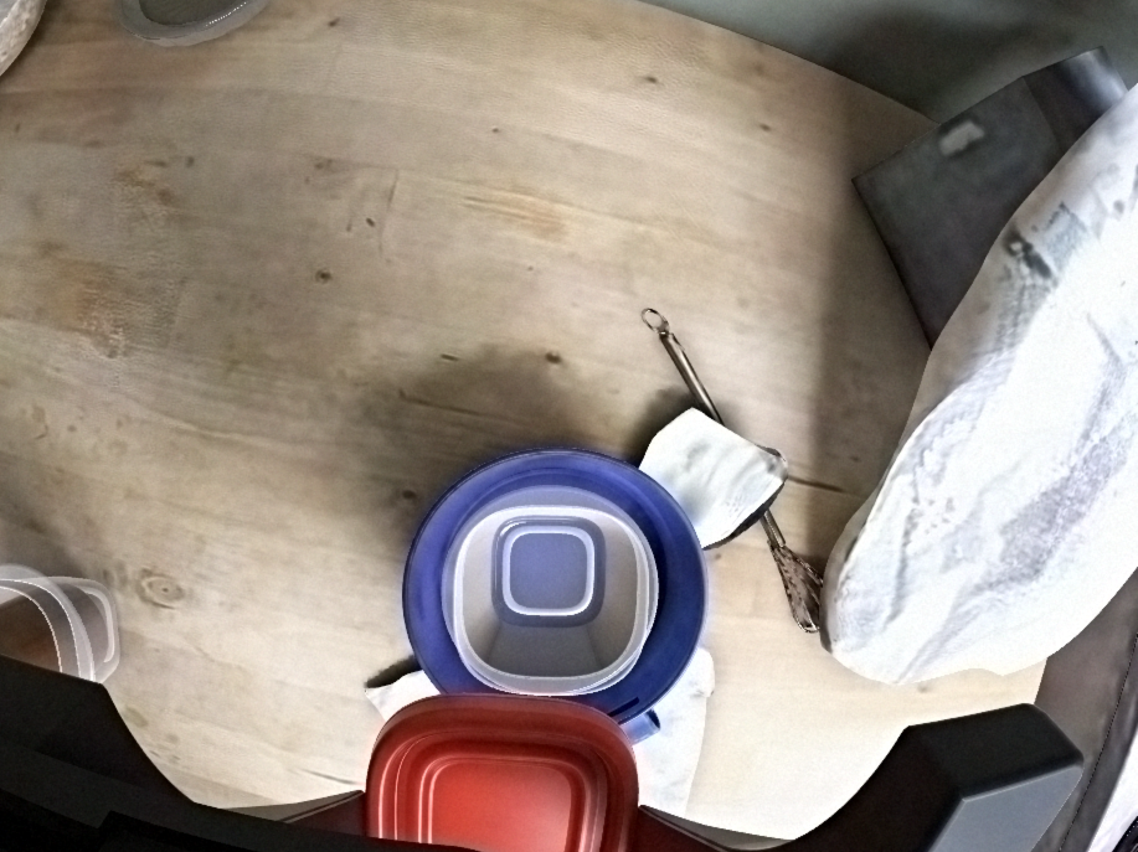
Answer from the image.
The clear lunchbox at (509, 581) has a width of 7.3 cm.
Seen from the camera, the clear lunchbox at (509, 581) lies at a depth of 25.6 cm.
